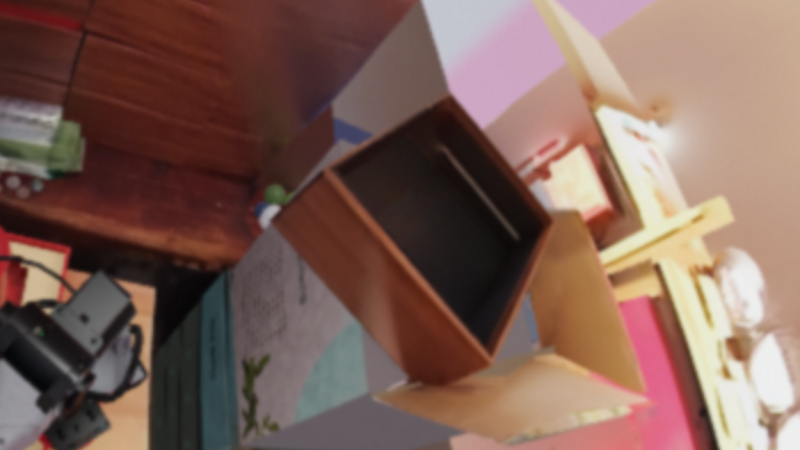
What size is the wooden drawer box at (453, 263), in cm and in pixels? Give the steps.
True size: about 24.8 cm
Opposite edges: (352, 148), (510, 328)
Size in the image = sqrt((510 - 352)^2 + (328 - 148)^2) = 240 px
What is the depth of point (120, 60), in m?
0.680
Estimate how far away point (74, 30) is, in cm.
61.2
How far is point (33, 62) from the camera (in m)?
0.632
